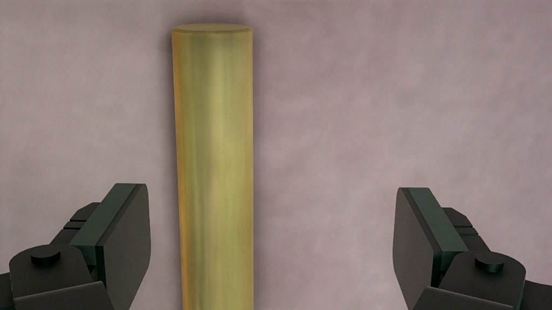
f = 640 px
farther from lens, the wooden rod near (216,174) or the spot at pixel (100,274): The wooden rod near (216,174)
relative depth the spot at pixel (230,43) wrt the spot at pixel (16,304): 11 cm
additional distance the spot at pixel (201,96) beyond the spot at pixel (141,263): 5 cm
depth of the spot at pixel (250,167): 21 cm
